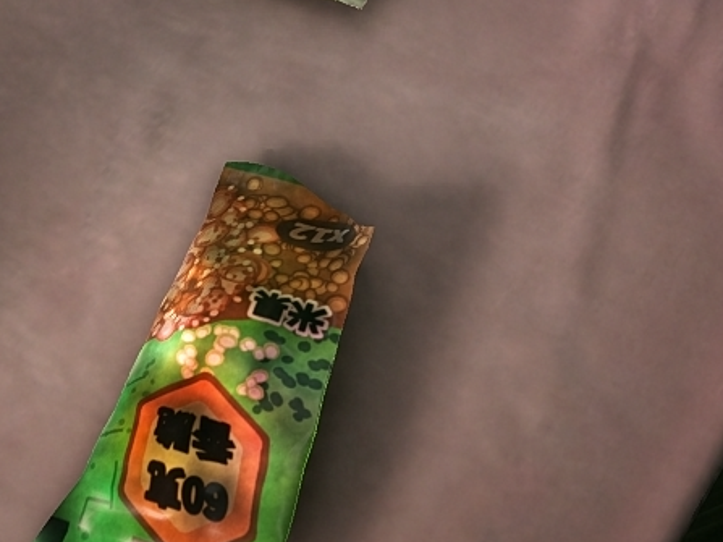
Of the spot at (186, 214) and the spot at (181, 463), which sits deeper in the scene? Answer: the spot at (186, 214)
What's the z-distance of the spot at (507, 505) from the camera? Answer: approx. 19.4 inches
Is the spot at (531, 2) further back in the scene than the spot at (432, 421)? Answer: yes
